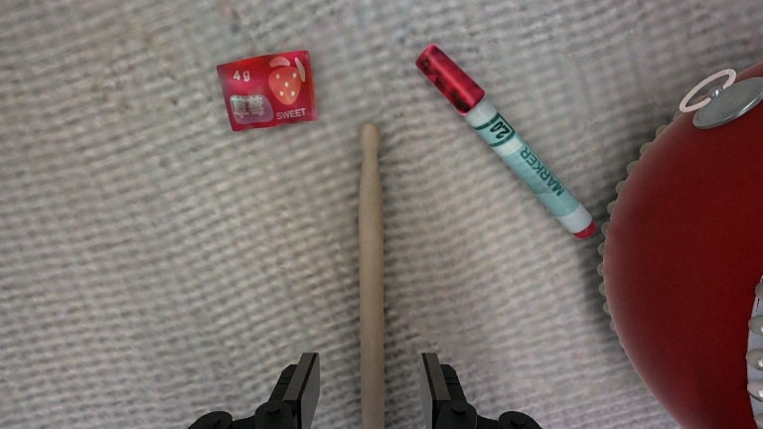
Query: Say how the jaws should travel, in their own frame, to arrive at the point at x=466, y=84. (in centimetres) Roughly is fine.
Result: right: 5, up: 14, forward: 7
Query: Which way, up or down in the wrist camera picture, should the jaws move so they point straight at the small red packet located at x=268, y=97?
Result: up
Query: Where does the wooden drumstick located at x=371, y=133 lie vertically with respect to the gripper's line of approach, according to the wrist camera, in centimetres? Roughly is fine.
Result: up: 11
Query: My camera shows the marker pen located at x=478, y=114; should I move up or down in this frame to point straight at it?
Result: up
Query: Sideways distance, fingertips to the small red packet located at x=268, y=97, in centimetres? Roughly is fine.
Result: left: 6
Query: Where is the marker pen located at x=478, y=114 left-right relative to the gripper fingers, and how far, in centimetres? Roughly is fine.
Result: right: 6
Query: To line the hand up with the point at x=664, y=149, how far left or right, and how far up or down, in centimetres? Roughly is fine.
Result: right: 15, up: 10
